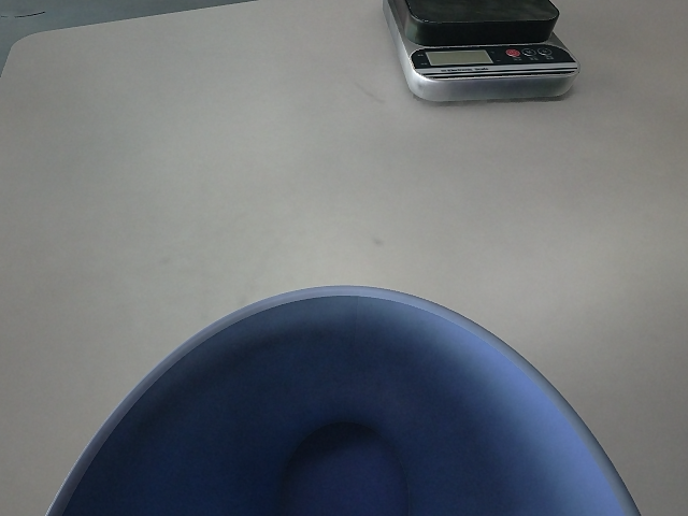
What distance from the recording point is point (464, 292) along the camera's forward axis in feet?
0.602

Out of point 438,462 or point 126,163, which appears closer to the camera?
point 438,462

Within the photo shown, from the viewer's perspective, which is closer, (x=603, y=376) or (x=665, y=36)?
(x=603, y=376)

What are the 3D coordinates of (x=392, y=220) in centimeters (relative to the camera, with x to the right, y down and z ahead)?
(3.2, -2.5, 21.1)

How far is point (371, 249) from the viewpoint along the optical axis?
19.9 cm

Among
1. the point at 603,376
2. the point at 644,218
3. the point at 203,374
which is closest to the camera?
the point at 203,374

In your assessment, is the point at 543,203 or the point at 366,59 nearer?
the point at 543,203

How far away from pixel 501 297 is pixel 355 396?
0.114 m

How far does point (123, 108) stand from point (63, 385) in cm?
23.1

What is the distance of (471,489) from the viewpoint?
0.082m

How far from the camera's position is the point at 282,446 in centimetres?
12.0

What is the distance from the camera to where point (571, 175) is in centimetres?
23.3

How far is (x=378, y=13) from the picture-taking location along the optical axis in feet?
1.211

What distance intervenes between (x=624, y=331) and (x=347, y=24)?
0.381m

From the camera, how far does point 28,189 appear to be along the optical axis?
0.225 metres

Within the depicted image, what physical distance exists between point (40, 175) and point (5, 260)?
73 millimetres

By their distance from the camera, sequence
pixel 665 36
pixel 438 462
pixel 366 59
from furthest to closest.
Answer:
1. pixel 665 36
2. pixel 366 59
3. pixel 438 462

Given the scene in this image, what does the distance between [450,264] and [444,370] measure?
131 mm

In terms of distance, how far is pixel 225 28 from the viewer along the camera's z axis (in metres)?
0.349

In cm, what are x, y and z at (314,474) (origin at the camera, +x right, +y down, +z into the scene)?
(-1.2, 8.7, 12.8)

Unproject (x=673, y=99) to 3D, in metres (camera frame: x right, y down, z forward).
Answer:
(0.292, -0.140, 0.282)

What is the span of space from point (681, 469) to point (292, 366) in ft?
0.598

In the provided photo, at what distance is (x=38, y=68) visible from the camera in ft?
1.006
